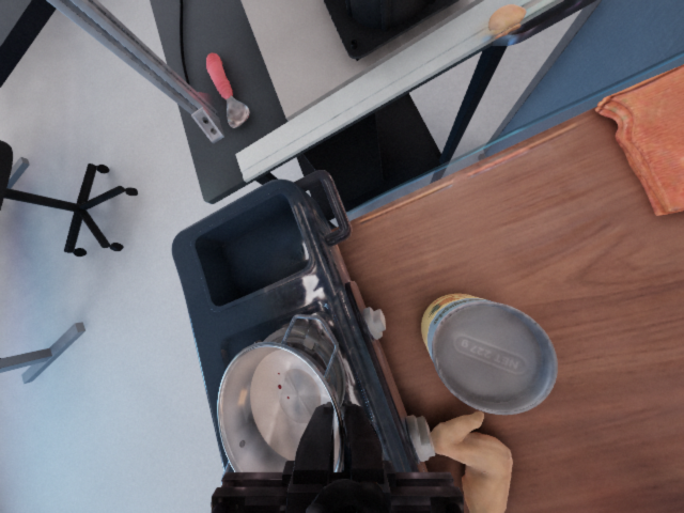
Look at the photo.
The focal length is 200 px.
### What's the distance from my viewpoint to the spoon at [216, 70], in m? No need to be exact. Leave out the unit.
0.26

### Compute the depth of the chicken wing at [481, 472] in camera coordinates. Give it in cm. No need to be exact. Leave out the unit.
15

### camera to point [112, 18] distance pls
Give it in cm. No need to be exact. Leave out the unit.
17

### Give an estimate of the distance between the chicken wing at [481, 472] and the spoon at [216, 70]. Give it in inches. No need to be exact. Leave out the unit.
20

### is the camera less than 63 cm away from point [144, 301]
no

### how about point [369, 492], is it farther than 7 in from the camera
no

